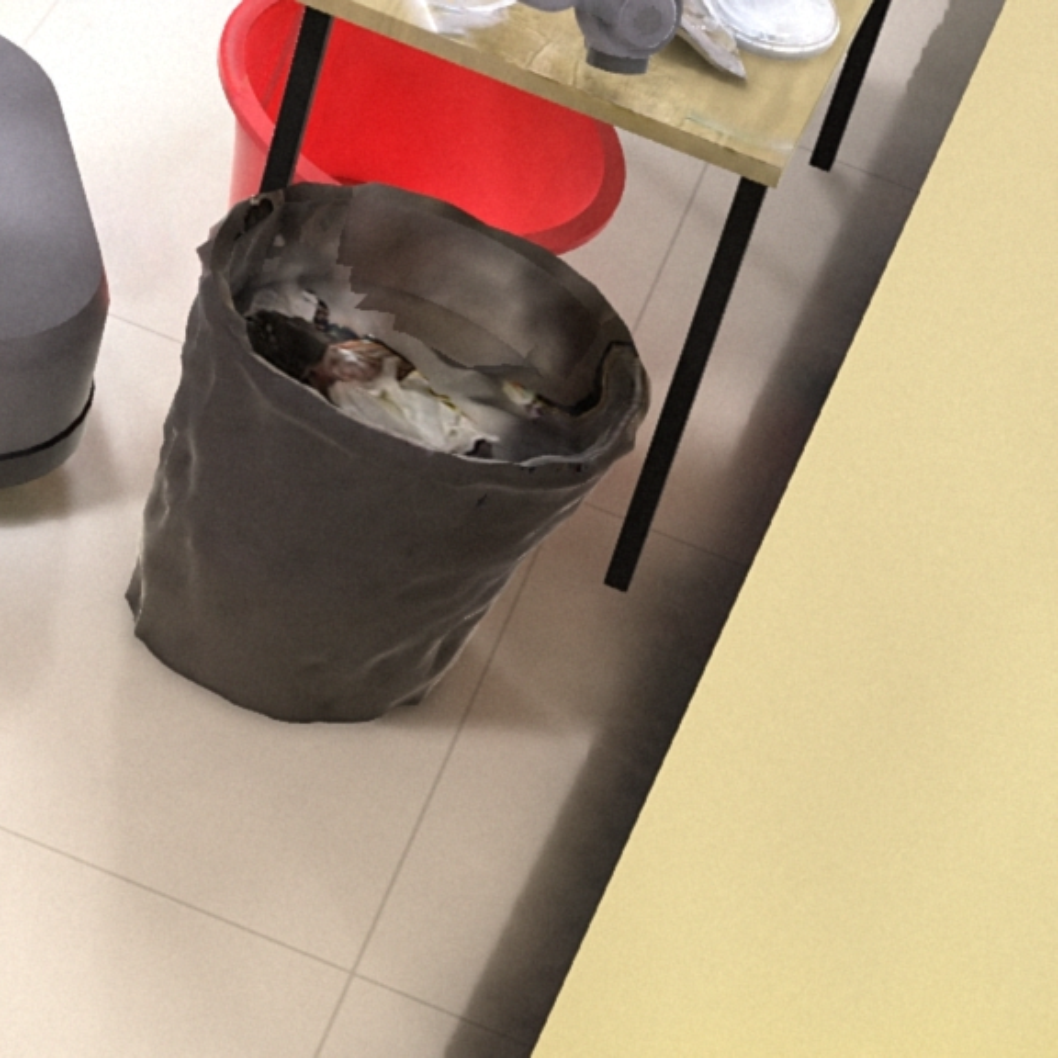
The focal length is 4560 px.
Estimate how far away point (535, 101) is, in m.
5.160
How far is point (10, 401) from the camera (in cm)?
461.9
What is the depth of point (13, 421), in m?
4.643
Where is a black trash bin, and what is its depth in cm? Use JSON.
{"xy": [357, 535], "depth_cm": 440.8}
